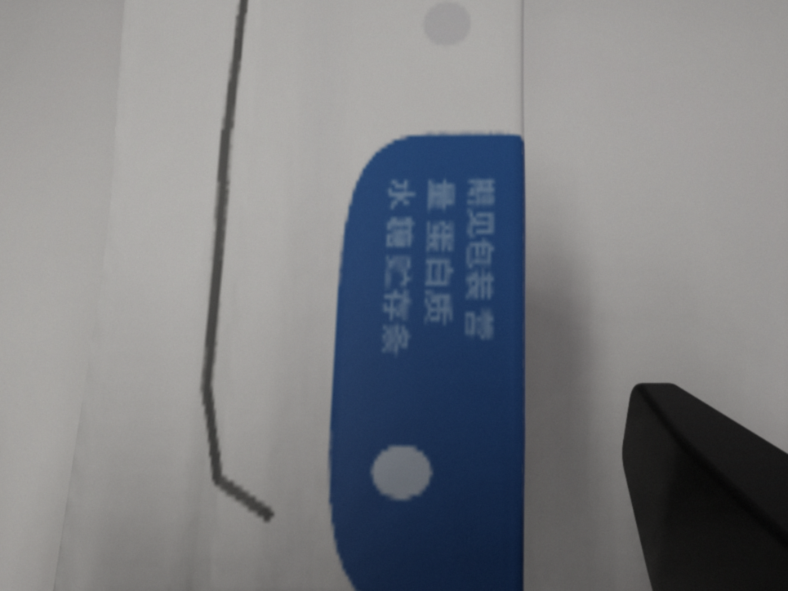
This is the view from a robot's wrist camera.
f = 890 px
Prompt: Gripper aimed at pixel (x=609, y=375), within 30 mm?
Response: No.

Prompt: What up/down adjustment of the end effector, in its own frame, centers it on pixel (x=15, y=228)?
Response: Down: 17 mm.

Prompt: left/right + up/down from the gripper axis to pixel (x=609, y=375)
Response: Right: 55 mm, then down: 40 mm.

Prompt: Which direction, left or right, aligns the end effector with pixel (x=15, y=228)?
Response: Left.

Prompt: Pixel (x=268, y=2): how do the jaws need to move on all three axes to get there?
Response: Left: 3 mm, then up: 44 mm, then forward: 7 mm.

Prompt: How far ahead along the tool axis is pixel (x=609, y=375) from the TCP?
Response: 74 mm.

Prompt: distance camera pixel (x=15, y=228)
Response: 191 mm.

